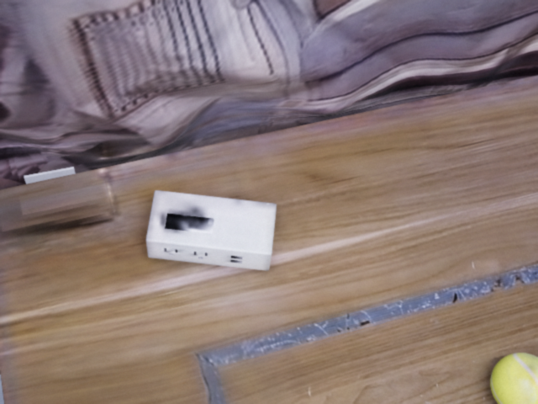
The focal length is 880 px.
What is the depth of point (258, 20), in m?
0.953
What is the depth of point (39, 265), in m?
1.012
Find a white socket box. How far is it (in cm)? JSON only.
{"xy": [218, 225], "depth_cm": 100.0}
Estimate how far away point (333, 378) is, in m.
0.971
